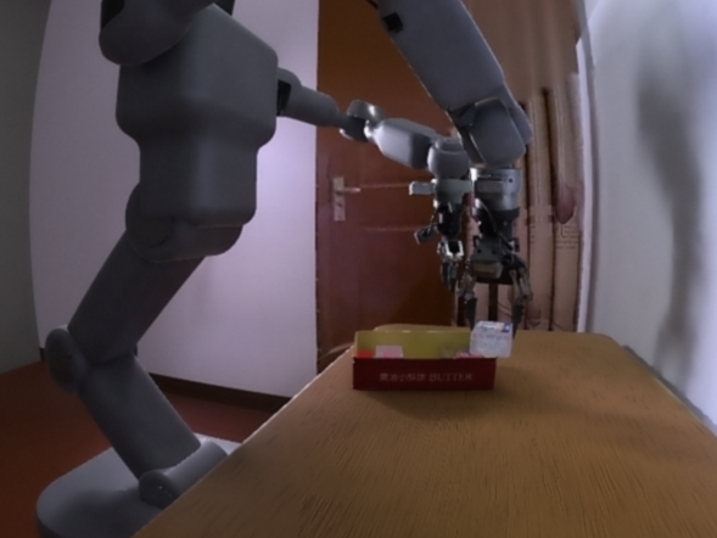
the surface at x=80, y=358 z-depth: 763 mm
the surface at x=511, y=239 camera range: 583 mm
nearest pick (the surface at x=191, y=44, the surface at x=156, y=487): The surface at x=191, y=44
